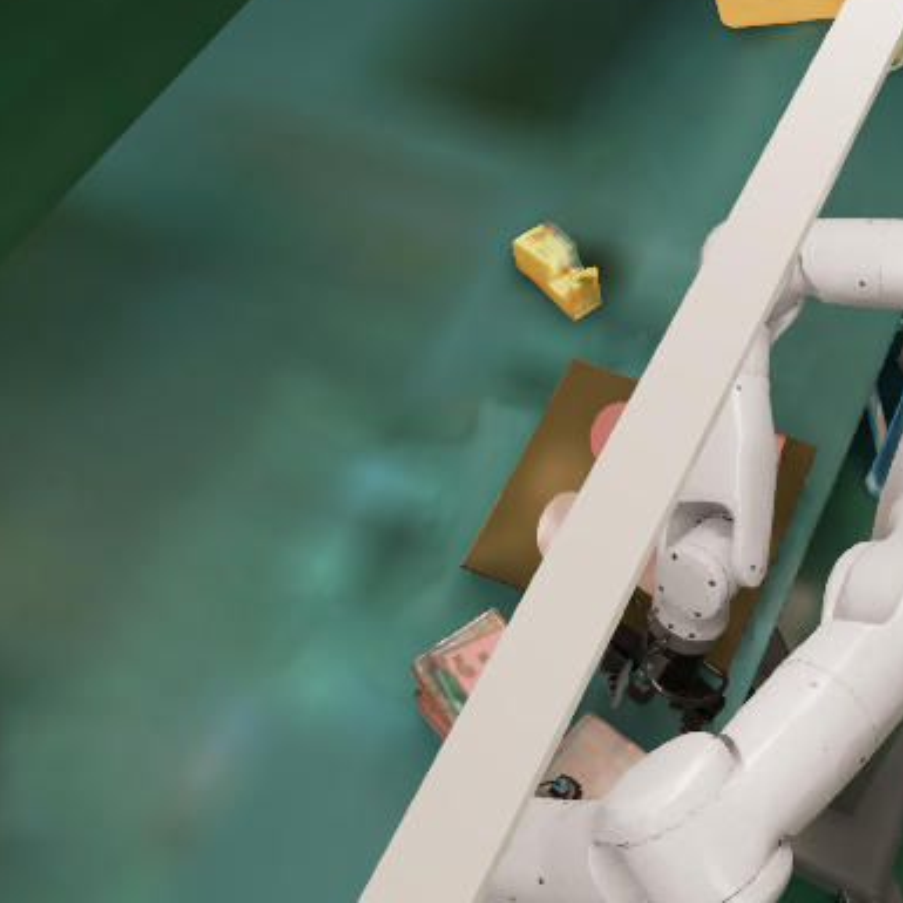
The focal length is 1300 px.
The yellow tape dispenser near column 554, row 254 is roughly 7 cm across.
In the real world, the longest dimension of the yellow tape dispenser near column 554, row 254 is about 15 cm.
From where the picture was taken, the cardboard sheet near column 554, row 446 is about 167 cm away.
The camera is separated from the yellow tape dispenser near column 554, row 254 by 186 cm.
